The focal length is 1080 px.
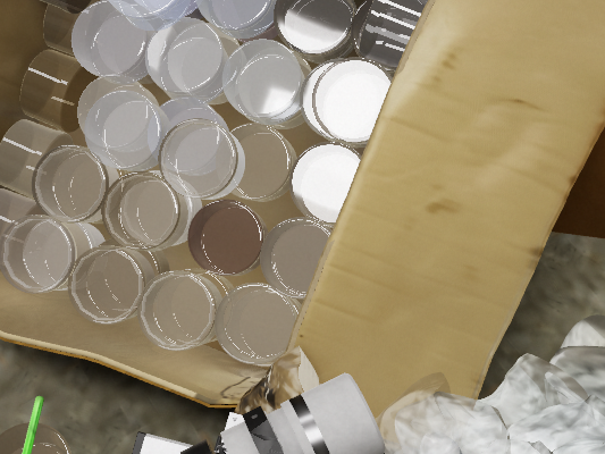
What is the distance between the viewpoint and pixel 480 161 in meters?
1.121

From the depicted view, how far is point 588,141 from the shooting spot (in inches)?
44.87

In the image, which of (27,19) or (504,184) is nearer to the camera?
(504,184)

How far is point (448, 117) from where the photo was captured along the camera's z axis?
1.106 meters

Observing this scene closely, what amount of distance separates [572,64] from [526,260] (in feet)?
0.694

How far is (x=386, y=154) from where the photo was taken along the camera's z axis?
109.5cm

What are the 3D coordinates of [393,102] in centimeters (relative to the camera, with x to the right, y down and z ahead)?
(9.2, -12.6, 109.6)

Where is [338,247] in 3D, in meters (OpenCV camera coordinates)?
(0.037, 0.021, 1.094)

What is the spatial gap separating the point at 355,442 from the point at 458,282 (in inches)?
19.66

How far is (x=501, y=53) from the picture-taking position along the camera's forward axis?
111.2cm

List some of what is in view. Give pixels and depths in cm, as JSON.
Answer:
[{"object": "reddish-brown container", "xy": [226, 241], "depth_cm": 132.4}]

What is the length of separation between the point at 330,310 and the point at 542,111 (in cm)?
30.3

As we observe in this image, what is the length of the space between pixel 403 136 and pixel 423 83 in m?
0.058

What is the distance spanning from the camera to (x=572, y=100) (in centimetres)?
113.3

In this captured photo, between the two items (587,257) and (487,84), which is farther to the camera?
(587,257)

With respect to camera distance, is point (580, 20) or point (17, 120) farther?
point (17, 120)

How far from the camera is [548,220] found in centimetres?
114.1

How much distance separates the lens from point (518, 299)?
1145mm
